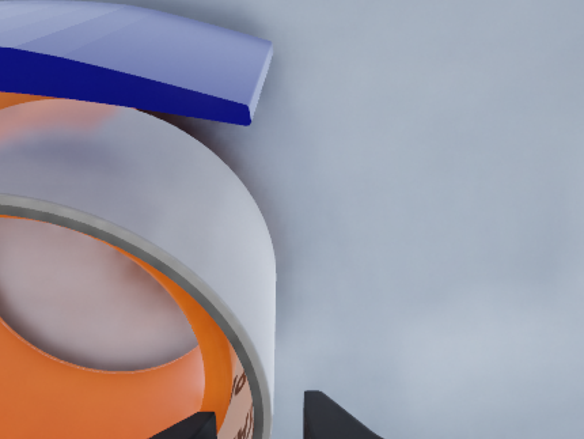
Depth reading at the tape roll at (99, 169)? Use a full sentence.
=> The camera is separated from the tape roll at (99, 169) by 98 millimetres.
Work out how much farther point (321, 374) lies from the camera than point (432, 38) does. Use a full sentence.
=> The camera's distance to point (321, 374) is greater than its distance to point (432, 38) by 35 millimetres.
Camera distance of point (352, 162)? Use a full sentence.
=> From where the picture was taken, point (352, 162) is about 135 millimetres away.
How far off is the tape roll at (99, 169) from point (432, 38)? Use a full sentence.
=> Measured in 3D, the distance from point (432, 38) to the tape roll at (99, 169) is 71 millimetres.
Tell which is farther away: point (421, 125) or point (193, 243). Use a full sentence.
=> Ranking point (421, 125) and point (193, 243) by depth, the farther comes out as point (421, 125).
distance from camera to point (146, 143)? Use a full sentence.
=> The range from the camera to point (146, 143) is 113 millimetres.
